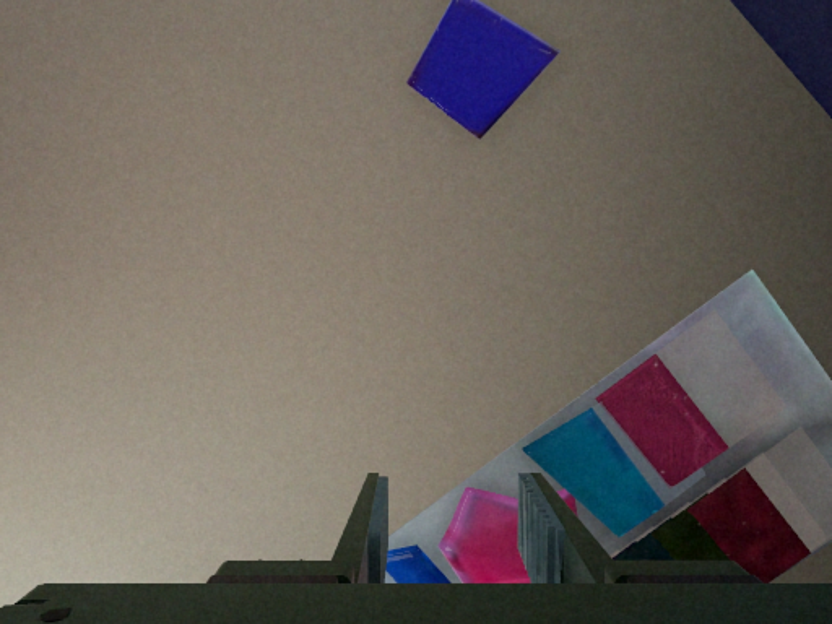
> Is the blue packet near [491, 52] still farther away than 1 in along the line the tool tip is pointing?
Yes.
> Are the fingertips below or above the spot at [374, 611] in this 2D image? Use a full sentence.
In the 2D image, the fingertips are above the spot at [374, 611].
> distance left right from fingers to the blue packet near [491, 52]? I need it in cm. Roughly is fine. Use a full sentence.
The sideways correction needed to align the end effector with the blue packet near [491, 52] is 2 cm right.
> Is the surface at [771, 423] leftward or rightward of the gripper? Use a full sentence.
To line up with the surface at [771, 423], the gripper must shift right.
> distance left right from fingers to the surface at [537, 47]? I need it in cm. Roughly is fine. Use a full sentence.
For the fingers to line up with the surface at [537, 47], the hand should shift 4 cm right.
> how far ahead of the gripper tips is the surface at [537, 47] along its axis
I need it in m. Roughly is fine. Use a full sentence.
Projected onto the approach axis, the distance from the fingertips to the surface at [537, 47] comes to 0.06 m.
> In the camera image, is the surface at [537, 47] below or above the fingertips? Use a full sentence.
The surface at [537, 47] appears above the fingertips in the camera image.
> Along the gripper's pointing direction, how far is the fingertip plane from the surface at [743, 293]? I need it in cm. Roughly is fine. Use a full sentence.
The approach depth from the fingertips to the surface at [743, 293] is about 8 cm.
